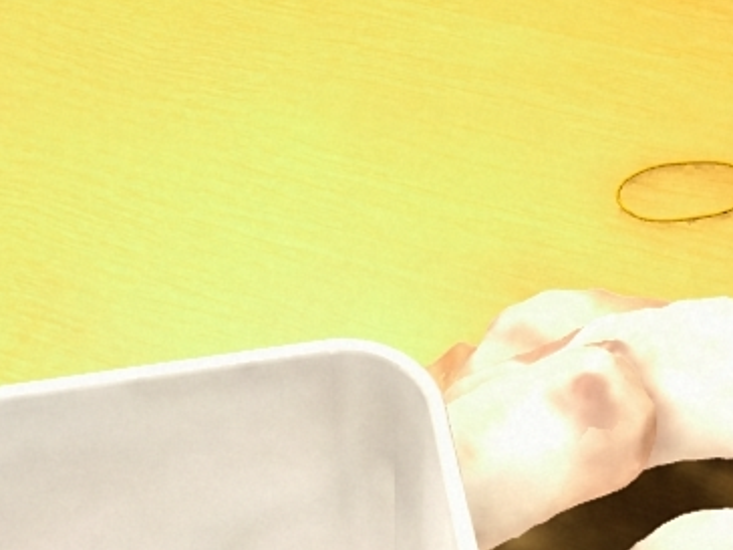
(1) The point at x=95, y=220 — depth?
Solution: 766 millimetres
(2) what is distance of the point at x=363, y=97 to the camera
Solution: 809 millimetres
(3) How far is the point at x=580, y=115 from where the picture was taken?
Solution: 793 millimetres
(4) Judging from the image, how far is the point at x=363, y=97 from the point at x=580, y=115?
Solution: 99 millimetres
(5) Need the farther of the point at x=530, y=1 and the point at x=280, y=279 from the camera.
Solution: the point at x=530, y=1
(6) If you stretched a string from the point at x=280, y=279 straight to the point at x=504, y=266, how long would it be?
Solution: 93 millimetres
